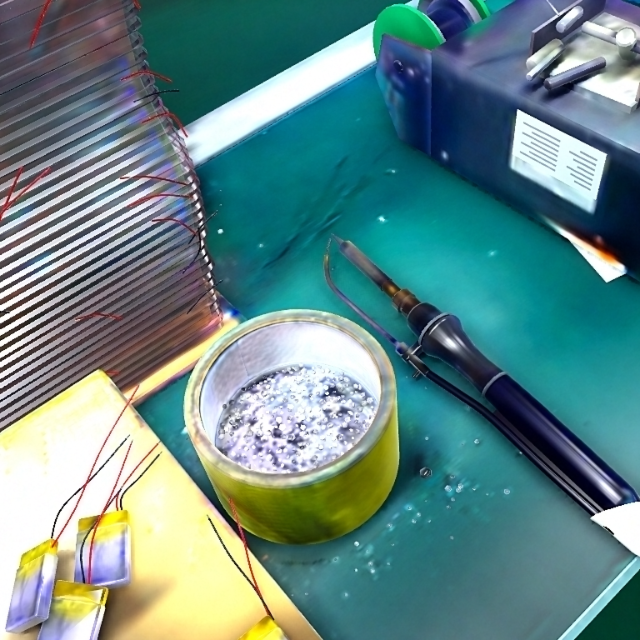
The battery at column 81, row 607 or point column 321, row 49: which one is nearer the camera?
The battery at column 81, row 607.
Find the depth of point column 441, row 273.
41.0 cm.
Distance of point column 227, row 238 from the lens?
44.7 cm.
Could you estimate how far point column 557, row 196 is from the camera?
39.8 cm.
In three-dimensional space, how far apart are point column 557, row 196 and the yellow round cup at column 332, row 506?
21.2 cm.
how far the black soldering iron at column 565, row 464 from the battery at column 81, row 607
20.0 cm.
